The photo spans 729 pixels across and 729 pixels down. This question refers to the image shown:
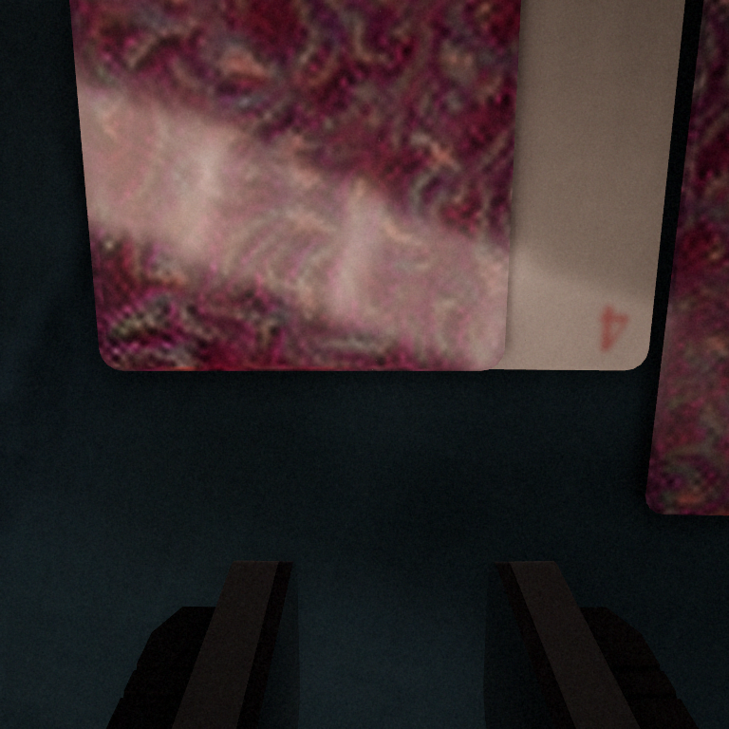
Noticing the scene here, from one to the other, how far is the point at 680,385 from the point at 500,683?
0.180 ft

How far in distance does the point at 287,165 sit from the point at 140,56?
0.023 meters

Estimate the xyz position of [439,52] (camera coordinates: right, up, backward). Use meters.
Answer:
(0.010, 0.040, -0.108)

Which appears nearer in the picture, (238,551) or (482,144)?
(482,144)

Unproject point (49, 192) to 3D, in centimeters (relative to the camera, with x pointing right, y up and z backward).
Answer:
(-4.3, 2.4, -11.6)

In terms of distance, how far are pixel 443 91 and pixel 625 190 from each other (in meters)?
0.028

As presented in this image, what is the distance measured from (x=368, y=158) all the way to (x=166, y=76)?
2.8 centimetres

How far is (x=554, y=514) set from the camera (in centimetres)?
13.0

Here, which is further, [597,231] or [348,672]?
[348,672]

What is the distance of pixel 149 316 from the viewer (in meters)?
0.117

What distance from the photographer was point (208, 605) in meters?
0.133

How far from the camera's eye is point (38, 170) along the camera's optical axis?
4.55 inches

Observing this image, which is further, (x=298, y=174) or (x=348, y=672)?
(x=348, y=672)

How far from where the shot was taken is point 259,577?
0.088 metres

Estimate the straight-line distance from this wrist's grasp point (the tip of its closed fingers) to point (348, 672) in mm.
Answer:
49

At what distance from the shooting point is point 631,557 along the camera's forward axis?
0.132 metres

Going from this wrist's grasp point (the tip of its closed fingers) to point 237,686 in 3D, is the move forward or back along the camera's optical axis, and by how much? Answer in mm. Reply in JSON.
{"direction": "back", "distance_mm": 20}

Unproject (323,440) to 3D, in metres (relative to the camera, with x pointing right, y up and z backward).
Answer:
(-0.006, -0.011, -0.126)

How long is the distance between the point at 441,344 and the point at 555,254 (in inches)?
0.78

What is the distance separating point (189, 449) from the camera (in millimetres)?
126

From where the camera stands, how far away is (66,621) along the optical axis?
13.4cm

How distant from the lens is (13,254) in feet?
0.389

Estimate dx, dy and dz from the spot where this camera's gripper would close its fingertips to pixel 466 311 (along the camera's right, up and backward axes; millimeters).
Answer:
(11, 40, -26)

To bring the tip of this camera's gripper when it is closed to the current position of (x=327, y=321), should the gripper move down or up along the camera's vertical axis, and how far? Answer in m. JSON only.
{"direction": "up", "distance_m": 0.039}

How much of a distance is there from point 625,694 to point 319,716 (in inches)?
2.97
